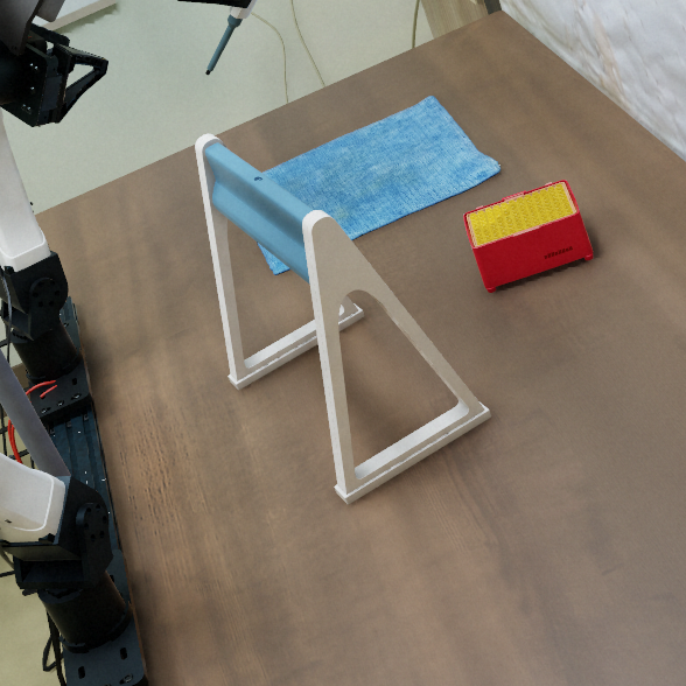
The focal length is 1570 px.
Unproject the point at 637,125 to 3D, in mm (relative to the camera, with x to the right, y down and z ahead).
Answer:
(358, -265, 1916)

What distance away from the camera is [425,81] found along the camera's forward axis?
2246mm

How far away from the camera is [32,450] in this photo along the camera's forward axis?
155.3 centimetres

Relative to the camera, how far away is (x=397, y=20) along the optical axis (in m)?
3.230

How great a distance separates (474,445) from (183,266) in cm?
64.9

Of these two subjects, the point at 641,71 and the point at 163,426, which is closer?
the point at 163,426

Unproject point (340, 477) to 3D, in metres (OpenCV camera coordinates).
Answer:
(-0.003, 0.128, 1.495)

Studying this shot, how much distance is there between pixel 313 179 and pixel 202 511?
667 millimetres

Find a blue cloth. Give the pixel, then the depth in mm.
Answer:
[410,155], 2058 mm

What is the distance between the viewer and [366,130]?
2.170 meters

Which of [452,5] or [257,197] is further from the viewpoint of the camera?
[452,5]

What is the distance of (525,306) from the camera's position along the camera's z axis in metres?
1.672

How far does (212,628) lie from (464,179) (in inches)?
29.70

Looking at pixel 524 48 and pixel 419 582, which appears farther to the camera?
pixel 524 48

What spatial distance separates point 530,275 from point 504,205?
0.277 ft

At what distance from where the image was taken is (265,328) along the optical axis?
182.4 centimetres

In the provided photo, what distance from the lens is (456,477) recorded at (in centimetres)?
147.3

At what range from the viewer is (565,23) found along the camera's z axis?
2.099m
